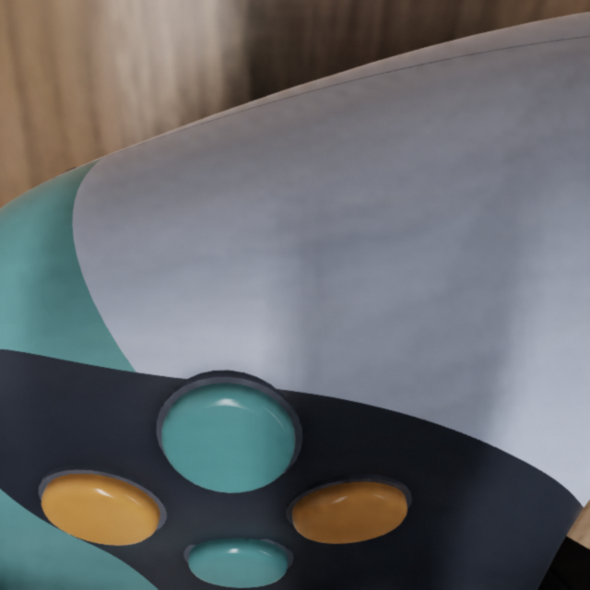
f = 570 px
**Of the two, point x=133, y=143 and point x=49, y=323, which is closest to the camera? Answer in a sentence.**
Point x=49, y=323 is closer to the camera.

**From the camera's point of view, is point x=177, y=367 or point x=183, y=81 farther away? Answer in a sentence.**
My answer is point x=183, y=81.

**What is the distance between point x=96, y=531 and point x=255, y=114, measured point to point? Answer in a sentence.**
It's about 0.032m.

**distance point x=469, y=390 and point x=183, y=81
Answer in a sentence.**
It comes to 0.080m.

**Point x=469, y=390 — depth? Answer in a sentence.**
The camera is 0.035m from point x=469, y=390.

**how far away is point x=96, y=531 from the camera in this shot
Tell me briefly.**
Roughly 0.041m from the viewpoint.

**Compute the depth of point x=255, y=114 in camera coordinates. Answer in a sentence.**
That's 0.041m.

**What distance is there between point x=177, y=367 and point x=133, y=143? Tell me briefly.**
Straight line: 0.079m.

